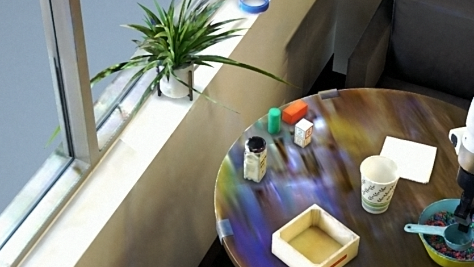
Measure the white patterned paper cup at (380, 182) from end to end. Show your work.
Physical size ≈ 13.1 cm
Edges: (380, 155), (380, 212)
Size in the image = 212 - 155 = 57 px
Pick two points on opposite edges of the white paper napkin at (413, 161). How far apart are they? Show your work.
Physical size ≈ 12.3 cm
Edges: (381, 153), (432, 166)
Size in the image = √((432 - 381)² + (166 - 153)²) = 53 px
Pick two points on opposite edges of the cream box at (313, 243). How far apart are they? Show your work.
Physical size ≈ 14.8 cm
Edges: (288, 222), (342, 266)
Size in the image = √((342 - 288)² + (266 - 222)²) = 70 px
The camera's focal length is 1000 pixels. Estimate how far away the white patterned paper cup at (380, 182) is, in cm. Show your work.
Distance from the camera = focal length · physical size / size in the image = 1000 · 13.1 / 57 = 229.8 cm
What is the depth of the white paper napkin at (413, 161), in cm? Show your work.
Distance from the camera = focal length · physical size / size in the image = 1000 · 12.3 / 53 = 232.1 cm
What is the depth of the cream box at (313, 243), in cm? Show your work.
Distance from the camera = focal length · physical size / size in the image = 1000 · 14.8 / 70 = 211.4 cm
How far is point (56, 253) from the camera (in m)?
2.48
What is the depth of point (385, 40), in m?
3.49
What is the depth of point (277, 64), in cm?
346.8
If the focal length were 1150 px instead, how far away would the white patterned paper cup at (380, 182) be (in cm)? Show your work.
Distance from the camera = focal length · physical size / size in the image = 1150 · 13.1 / 57 = 264.3 cm
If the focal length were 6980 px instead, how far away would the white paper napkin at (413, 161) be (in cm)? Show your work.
Distance from the camera = focal length · physical size / size in the image = 6980 · 12.3 / 53 = 1619.9 cm
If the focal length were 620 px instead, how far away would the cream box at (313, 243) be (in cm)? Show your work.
Distance from the camera = focal length · physical size / size in the image = 620 · 14.8 / 70 = 131.1 cm
